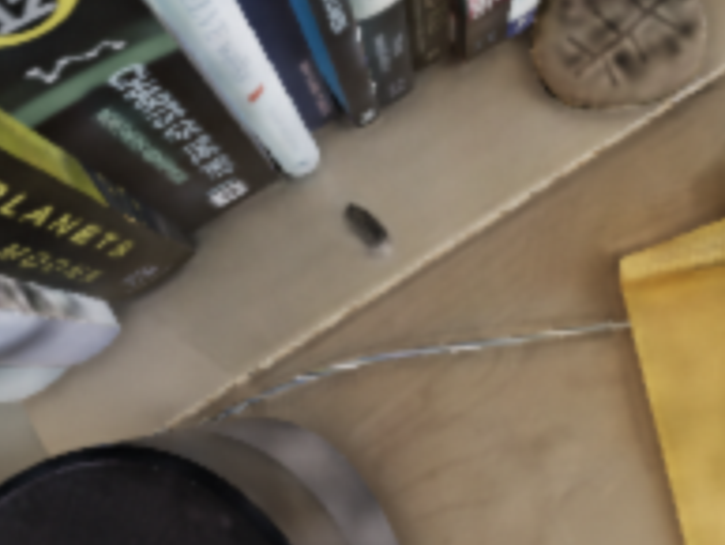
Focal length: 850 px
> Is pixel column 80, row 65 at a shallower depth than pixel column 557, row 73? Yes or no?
Yes.
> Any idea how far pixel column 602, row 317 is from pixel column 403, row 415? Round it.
Approx. 0.10 m.
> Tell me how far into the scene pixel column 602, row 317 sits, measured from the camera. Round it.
Approx. 0.37 m.
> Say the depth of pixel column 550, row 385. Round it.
Approx. 0.37 m.
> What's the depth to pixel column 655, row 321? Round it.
Approx. 0.36 m.
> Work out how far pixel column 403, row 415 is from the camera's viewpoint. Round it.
Approx. 0.37 m.
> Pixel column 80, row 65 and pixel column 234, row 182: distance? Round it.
Approx. 0.13 m.
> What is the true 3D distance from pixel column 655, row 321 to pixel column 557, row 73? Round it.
Approx. 0.12 m.
